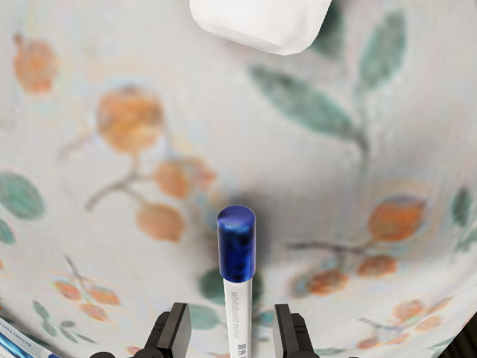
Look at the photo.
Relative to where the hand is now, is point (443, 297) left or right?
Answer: right
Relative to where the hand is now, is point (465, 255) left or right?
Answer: right
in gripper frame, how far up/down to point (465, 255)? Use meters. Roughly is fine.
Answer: up by 0.03
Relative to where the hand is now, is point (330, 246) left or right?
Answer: right
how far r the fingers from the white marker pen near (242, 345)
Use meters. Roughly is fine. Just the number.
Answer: 0.03
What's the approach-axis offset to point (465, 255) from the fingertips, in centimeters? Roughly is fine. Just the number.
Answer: 1
